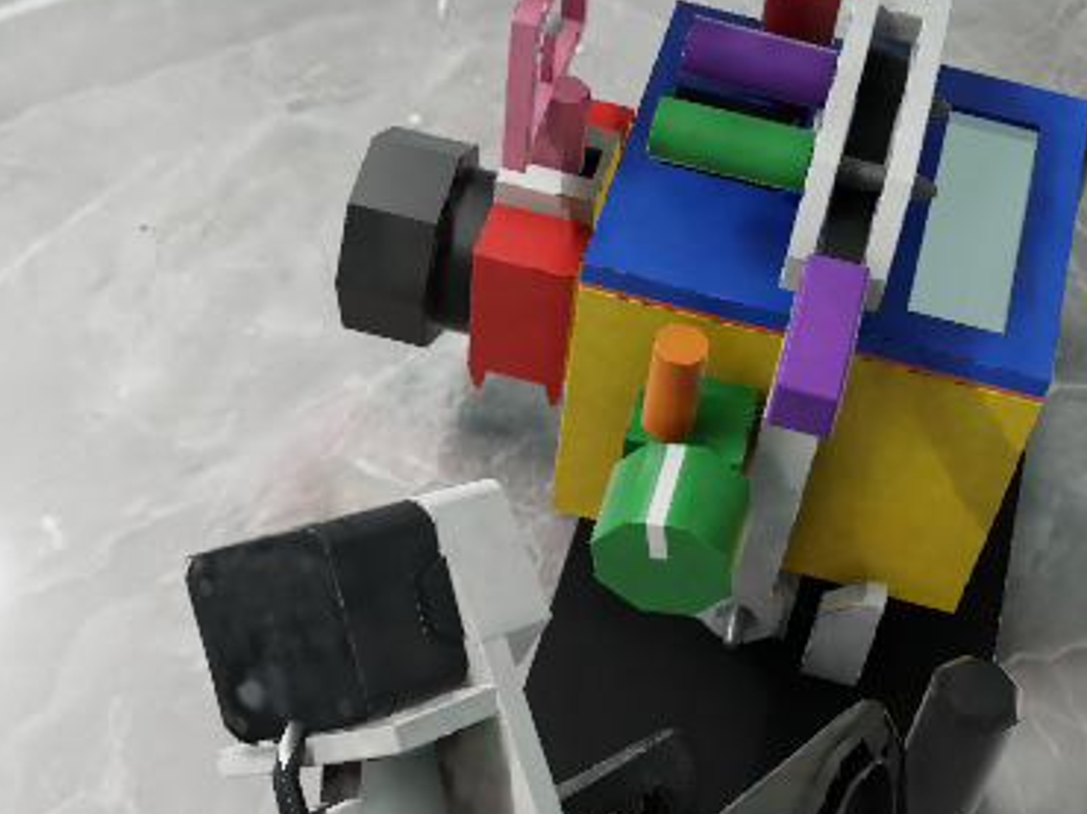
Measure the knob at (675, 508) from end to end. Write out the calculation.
Actual size ≈ 4.0 cm
Opposite edges: (650, 610), (691, 447)
Size in pixels = √((691 - 650)² + (610 - 447)²) = 168 px
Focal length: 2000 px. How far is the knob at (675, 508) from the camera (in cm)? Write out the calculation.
Depth = focal length × actual size / size in pixels = 2000 × 4.0 / 168 = 47.6 cm
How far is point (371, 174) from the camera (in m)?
0.51
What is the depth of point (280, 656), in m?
0.30
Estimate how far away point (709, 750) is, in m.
0.53
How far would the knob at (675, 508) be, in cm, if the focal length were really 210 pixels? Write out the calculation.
Depth = focal length × actual size / size in pixels = 210 × 4.0 / 168 = 5.0 cm
